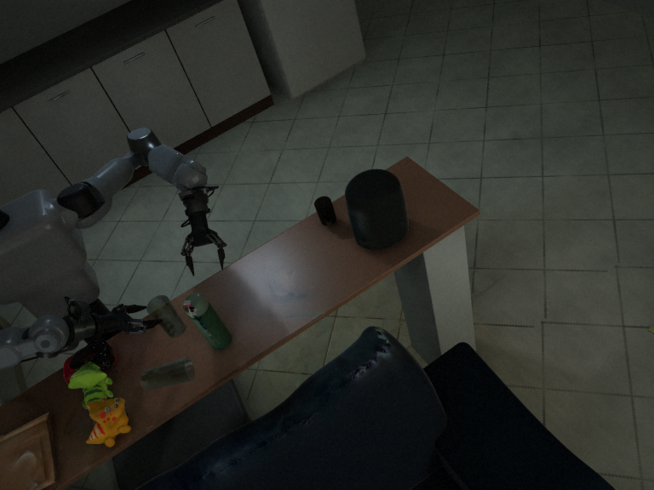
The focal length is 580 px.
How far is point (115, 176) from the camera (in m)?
1.812
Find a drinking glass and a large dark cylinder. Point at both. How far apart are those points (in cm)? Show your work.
Drinking glass: pixel (170, 318), depth ≈ 174.6 cm
Large dark cylinder: pixel (377, 210), depth ≈ 171.2 cm
Gap across the image ≈ 69.8 cm
Depth gap = 174.6 - 171.2 = 3.4 cm
Distance = √(gap across the image² + depth gap²) = √(69.8² + 3.4²) = 69.9 cm
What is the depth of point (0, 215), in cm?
162.9
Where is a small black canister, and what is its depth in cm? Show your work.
Pixel: (324, 211)
Edge pixels: (320, 197), (331, 224)
Span in pixels = √((331 - 320)² + (224 - 197)²) = 29 px
Physical span ≈ 10.3 cm
Depth = focal length · physical span / span in pixels = 580 · 10.3 / 29 = 206.0 cm
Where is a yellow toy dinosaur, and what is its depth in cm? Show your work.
Pixel: (104, 410)
Edge pixels: (108, 399), (108, 446)
Span in pixels = 446 - 399 = 47 px
Physical span ≈ 13.1 cm
Depth = focal length · physical span / span in pixels = 580 · 13.1 / 47 = 161.7 cm
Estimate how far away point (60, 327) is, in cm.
148.5
